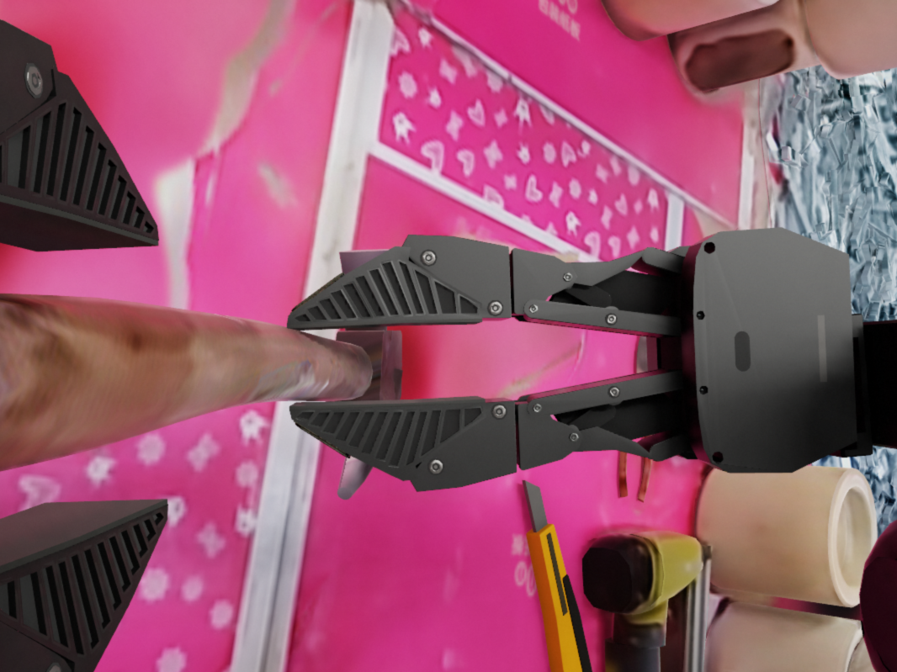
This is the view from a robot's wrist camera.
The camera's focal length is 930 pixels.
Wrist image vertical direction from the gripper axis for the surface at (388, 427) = down
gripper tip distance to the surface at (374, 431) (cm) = 11.6
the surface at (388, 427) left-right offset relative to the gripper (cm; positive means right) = 4.5
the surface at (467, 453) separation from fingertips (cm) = 13.5
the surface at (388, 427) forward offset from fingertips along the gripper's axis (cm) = 10.7
